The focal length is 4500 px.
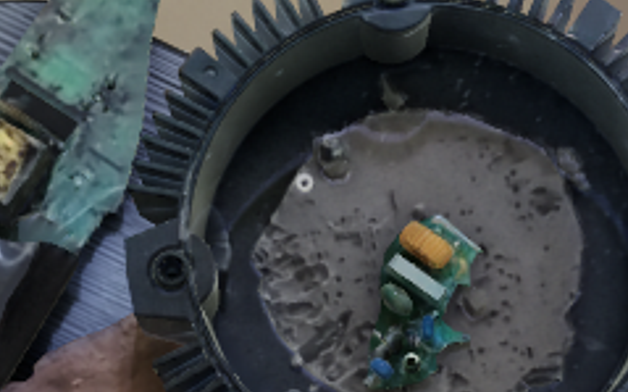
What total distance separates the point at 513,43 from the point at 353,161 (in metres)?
0.062

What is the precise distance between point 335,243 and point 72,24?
0.132 m

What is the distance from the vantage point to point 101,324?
1.420 meters

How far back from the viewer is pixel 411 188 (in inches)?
54.83

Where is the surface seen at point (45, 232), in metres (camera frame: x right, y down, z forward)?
(-0.085, 0.012, 1.426)

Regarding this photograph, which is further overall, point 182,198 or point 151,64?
point 151,64

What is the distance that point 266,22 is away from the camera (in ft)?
4.495

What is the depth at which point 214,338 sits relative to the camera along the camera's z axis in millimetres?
1374

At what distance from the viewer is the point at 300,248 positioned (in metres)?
1.388

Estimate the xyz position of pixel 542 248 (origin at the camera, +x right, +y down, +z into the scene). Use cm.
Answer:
(7.1, 1.6, 138.8)

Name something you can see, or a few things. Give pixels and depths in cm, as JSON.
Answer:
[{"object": "black finned round housing", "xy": [321, 193], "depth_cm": 139.2}, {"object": "small green circuit board", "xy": [411, 311], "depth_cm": 138.0}]

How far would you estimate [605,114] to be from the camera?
4.543 ft

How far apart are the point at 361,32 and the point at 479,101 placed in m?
0.046

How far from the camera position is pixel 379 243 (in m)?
1.389

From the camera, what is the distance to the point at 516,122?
1401 millimetres

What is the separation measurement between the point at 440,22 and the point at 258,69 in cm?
6.1
